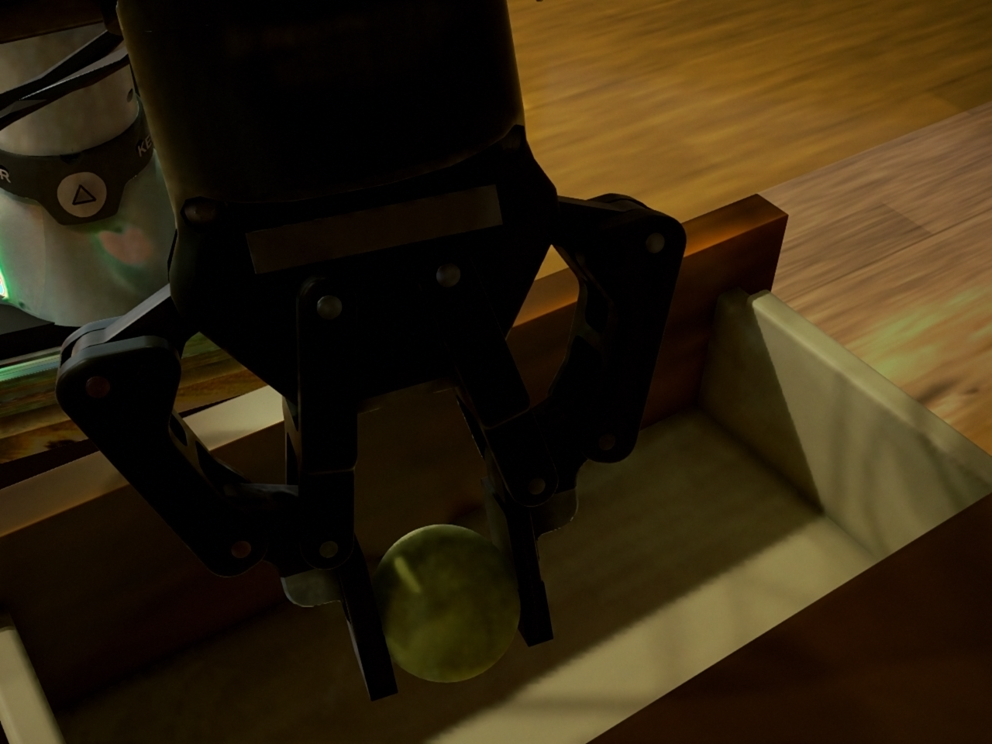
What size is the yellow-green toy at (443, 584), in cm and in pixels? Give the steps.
Actual size ≈ 3.7 cm
Edge pixels: (430, 525), (466, 679)
Size in pixels = √((466 − 430)² + (679 − 525)²) = 158 px
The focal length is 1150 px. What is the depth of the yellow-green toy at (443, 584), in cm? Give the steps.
Distance = focal length × actual size / size in pixels = 1150 × 3.7 / 158 = 26.9 cm
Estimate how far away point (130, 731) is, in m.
0.380
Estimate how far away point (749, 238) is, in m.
0.455
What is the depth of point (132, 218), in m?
0.853
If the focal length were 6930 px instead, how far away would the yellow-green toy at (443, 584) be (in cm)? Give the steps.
Distance = focal length × actual size / size in pixels = 6930 × 3.7 / 158 = 162.3 cm
